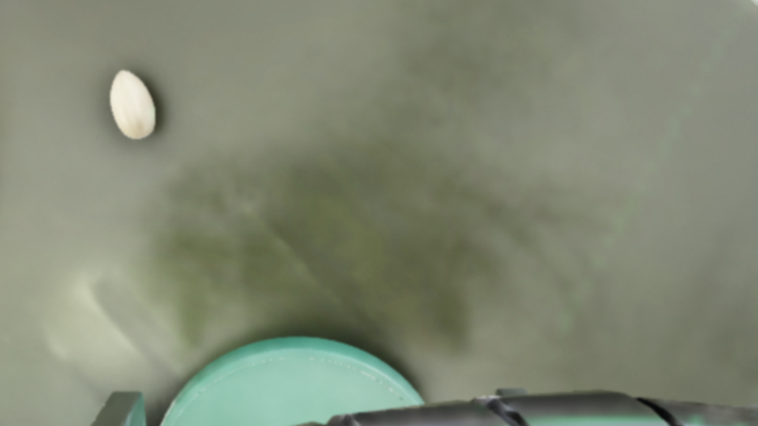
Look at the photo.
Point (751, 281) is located 127 mm from the end effector's fingertips.
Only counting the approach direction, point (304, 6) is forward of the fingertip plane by 10 mm.
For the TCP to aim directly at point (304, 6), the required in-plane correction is 5 mm to the left and 104 mm up.
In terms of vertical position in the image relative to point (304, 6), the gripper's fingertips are further down.
